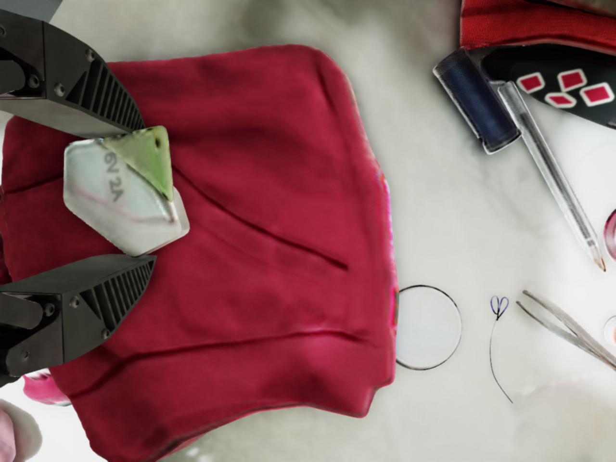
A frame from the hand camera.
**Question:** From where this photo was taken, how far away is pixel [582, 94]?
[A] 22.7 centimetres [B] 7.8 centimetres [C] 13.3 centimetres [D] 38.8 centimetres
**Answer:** A

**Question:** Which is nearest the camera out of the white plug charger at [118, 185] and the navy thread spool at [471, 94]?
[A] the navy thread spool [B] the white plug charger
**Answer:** B

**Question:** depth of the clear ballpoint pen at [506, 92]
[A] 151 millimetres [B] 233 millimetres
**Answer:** B

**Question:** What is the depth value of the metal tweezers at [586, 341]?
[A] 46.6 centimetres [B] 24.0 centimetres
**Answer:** B

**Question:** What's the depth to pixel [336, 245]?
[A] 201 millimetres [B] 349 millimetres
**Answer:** A

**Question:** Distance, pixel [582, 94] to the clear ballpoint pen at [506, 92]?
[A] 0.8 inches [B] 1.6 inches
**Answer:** B

